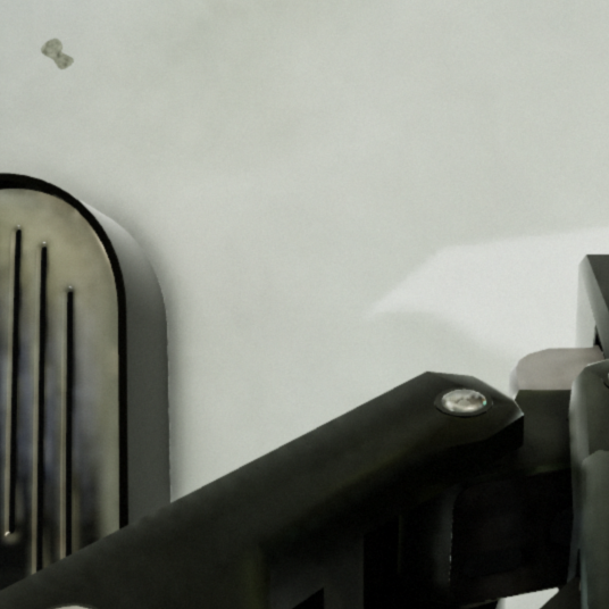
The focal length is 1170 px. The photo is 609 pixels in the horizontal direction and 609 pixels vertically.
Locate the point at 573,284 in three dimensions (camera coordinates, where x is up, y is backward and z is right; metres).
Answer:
(0.007, -0.406, 0.095)

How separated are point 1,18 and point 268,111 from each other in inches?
5.28

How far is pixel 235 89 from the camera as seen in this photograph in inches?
18.30

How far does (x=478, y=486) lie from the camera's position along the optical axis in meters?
0.116

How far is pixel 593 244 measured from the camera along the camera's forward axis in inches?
16.03

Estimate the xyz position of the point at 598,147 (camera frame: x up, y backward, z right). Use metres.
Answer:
(0.057, -0.414, 0.106)

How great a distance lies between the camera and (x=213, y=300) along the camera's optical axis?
0.447 meters

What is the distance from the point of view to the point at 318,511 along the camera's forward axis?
10.2 cm

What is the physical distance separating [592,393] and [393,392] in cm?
2.1

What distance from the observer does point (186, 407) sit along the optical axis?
0.441 metres

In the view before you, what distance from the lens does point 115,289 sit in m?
0.417

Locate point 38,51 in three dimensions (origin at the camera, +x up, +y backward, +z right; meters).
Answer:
(0.107, -0.497, -0.112)

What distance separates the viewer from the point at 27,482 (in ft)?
1.339

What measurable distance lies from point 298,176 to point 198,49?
0.239 ft

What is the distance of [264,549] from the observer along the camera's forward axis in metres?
0.097
